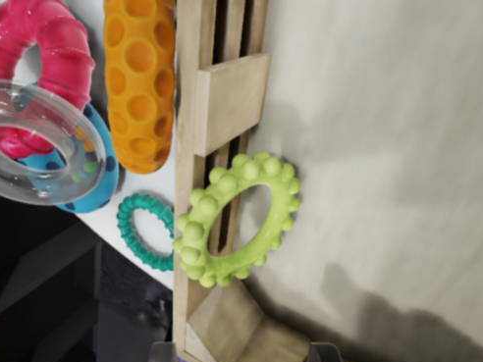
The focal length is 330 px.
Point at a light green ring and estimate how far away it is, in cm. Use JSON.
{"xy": [228, 186], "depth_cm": 12.5}
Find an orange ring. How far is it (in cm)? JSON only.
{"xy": [137, 75], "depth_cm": 10.0}
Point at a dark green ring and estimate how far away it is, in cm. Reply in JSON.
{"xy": [138, 199], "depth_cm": 22.5}
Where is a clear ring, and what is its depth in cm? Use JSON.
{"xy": [12, 179], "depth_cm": 19.3}
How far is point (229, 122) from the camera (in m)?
0.13
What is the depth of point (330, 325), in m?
0.19
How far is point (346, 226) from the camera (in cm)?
16.0
